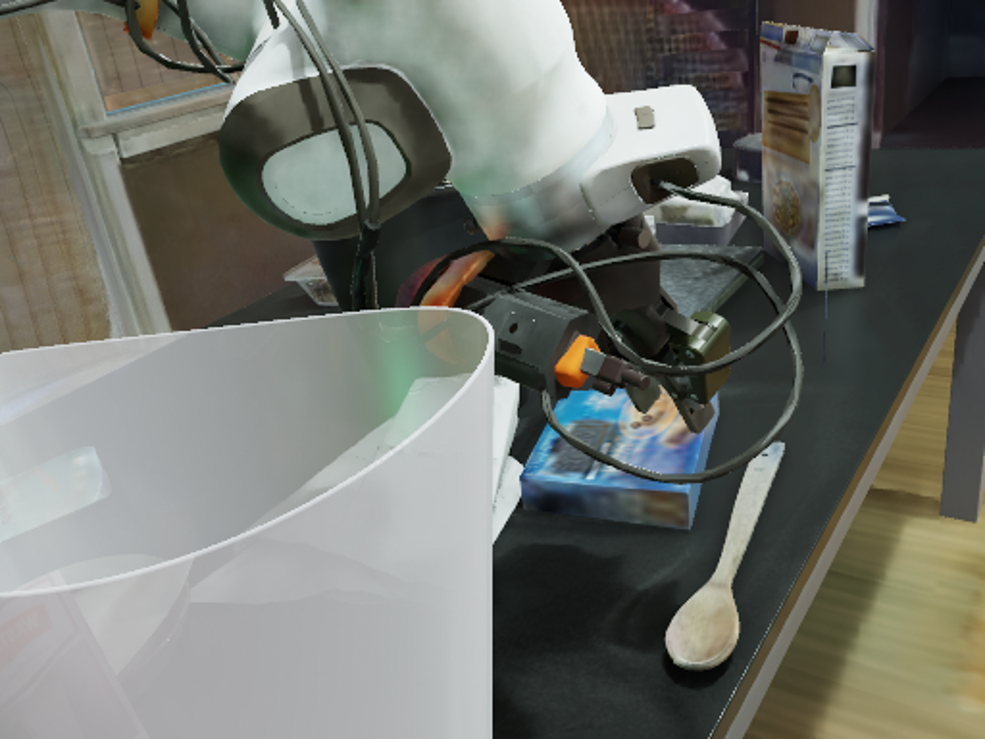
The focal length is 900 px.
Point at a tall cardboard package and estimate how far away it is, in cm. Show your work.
Pixel: (797, 120)
Edge pixels: (806, 282), (819, 29)
Span in pixels = √((819 - 806)² + (282 - 29)²) = 253 px
Actual span ≈ 31.2 cm
Distance = focal length × actual span / span in pixels = 900 × 31.2 / 253 = 111.0 cm
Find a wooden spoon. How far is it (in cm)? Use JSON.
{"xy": [701, 622], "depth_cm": 62.6}
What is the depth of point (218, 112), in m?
1.950
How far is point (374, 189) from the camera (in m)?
0.368
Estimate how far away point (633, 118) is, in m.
0.451
